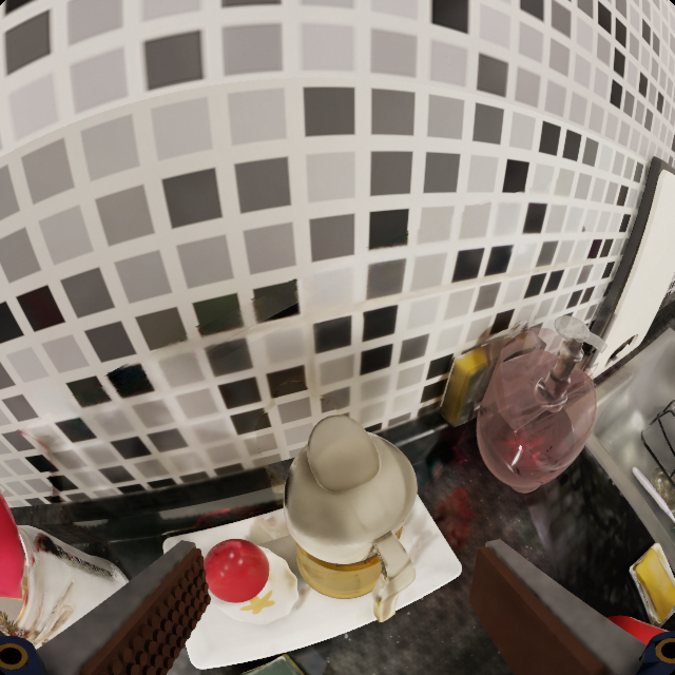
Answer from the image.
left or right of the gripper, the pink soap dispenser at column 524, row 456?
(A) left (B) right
(B) right

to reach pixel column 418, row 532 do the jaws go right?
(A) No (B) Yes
(B) Yes

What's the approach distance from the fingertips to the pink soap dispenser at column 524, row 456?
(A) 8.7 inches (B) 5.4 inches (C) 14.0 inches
(B) 5.4 inches

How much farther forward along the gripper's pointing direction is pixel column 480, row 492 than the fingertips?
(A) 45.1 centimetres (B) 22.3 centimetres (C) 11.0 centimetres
(B) 22.3 centimetres

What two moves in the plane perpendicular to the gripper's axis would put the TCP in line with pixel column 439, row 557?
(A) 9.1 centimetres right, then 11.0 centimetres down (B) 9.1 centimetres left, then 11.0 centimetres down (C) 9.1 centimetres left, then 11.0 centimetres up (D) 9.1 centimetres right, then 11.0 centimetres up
(A) 9.1 centimetres right, then 11.0 centimetres down

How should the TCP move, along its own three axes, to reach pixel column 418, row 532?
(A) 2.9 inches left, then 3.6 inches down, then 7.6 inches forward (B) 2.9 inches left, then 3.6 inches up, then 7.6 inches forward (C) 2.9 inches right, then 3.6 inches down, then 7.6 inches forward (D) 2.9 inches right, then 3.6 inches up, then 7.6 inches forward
(C) 2.9 inches right, then 3.6 inches down, then 7.6 inches forward

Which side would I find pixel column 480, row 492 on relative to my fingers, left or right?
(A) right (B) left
(A) right

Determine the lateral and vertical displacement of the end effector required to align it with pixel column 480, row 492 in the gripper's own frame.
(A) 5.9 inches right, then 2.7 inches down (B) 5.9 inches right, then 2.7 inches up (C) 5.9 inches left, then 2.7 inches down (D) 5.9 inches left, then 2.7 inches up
(A) 5.9 inches right, then 2.7 inches down

